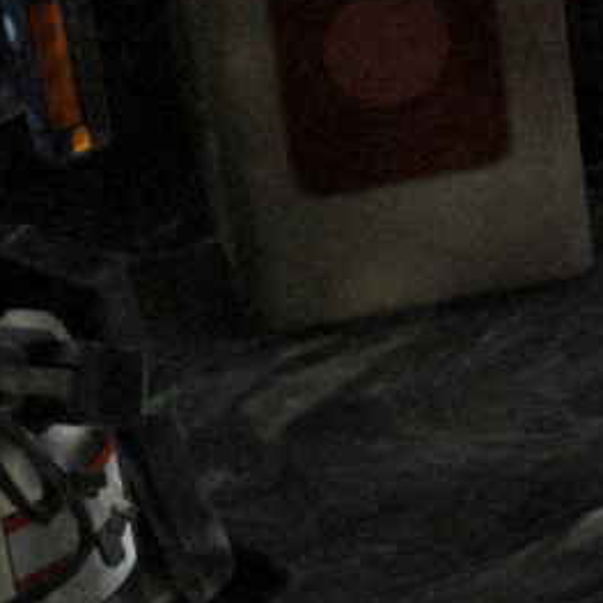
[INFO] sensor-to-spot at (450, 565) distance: 1.50 meters
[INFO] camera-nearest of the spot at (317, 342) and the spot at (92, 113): the spot at (92, 113)
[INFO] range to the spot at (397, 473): 1.57 meters
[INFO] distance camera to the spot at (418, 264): 1.69 meters
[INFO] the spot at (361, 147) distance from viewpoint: 1.67 meters
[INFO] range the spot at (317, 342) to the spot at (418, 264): 0.05 meters
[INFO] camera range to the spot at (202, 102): 1.73 meters
